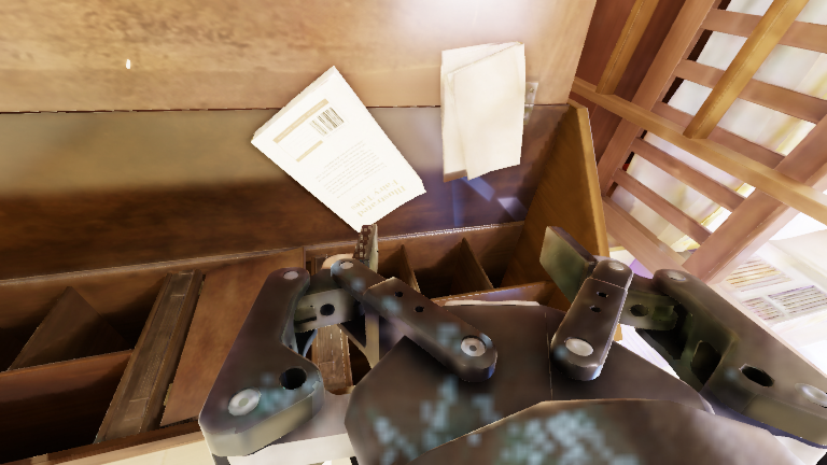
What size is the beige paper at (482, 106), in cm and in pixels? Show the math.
Real span ~ 18.0 cm
Endpoints: (482, 44), (482, 174)
Apparent span = 174 - 44 = 130 px
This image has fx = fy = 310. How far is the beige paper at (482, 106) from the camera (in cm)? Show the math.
Distance = focal length * real span / apparent span = 310 * 18.0 / 130 = 42.9 cm
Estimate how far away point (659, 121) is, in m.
0.767
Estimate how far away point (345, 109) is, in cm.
35.6
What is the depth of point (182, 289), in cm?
45.3
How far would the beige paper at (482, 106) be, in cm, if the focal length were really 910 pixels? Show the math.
Distance = focal length * real span / apparent span = 910 * 18.0 / 130 = 126.0 cm
